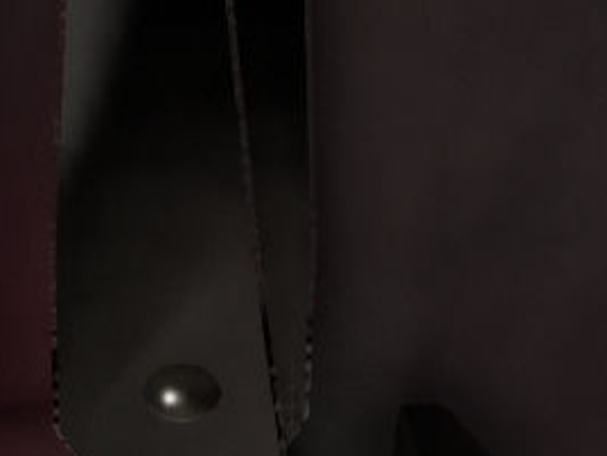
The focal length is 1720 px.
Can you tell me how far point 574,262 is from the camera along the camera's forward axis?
0.352ft

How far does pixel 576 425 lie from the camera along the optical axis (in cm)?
11.7

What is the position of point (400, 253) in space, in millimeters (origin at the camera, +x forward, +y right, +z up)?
(107, 6, -2)

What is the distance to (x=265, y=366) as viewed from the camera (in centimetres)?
10.7

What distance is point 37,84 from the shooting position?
0.187 meters

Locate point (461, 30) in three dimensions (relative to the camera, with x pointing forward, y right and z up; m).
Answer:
(0.096, 0.009, 0.011)

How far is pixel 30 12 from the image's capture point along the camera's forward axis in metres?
0.181

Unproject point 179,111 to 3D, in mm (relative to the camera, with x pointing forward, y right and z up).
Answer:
(95, -7, 6)

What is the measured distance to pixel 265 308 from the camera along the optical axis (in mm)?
104

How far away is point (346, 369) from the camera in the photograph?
11.3 cm

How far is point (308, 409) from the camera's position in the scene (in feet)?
0.366

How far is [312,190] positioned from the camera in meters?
0.100
